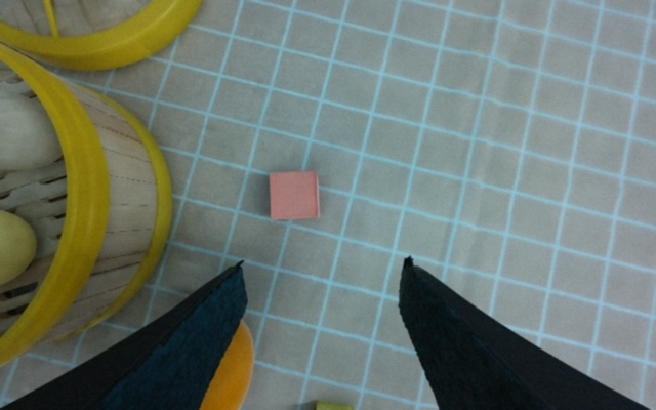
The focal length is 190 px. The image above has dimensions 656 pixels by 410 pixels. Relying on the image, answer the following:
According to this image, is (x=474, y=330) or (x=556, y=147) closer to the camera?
(x=474, y=330)

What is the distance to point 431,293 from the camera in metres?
0.062

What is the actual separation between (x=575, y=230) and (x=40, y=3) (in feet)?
1.597

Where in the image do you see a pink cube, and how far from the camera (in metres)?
[299,187], 0.139 metres

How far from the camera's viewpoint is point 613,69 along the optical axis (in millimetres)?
184

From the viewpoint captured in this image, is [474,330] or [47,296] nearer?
[474,330]

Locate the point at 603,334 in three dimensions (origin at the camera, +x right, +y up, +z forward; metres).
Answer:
(0.242, -0.114, 0.171)

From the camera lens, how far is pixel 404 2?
185 millimetres

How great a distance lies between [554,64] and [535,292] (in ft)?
0.698

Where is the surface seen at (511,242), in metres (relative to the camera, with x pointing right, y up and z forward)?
(0.164, -0.033, 0.173)

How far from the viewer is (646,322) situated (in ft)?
0.565

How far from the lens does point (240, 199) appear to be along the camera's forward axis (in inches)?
6.77

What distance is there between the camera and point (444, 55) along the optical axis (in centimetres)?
18.3

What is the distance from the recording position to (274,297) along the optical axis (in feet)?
0.553

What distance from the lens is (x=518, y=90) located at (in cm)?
18.1

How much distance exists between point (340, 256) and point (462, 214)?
114 millimetres

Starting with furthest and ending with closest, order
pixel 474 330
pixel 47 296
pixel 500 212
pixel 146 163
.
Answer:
1. pixel 500 212
2. pixel 146 163
3. pixel 47 296
4. pixel 474 330

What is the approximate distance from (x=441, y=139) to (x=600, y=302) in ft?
0.659
